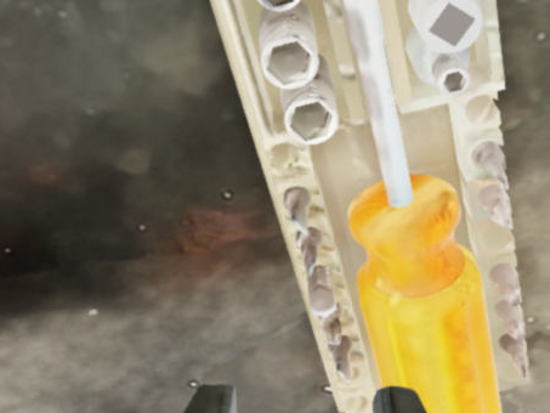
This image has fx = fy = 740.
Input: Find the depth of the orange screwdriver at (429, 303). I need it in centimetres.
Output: About 16.7 centimetres from the camera.
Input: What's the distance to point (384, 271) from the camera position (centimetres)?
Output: It's roughly 16.9 centimetres from the lens.
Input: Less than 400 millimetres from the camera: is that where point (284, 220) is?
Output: Yes.
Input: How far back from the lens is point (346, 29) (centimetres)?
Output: I'd say 15.8 centimetres.
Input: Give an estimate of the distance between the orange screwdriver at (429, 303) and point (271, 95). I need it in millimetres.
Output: Close to 60 millimetres.
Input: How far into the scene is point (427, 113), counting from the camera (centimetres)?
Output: Its depth is about 17.3 centimetres.
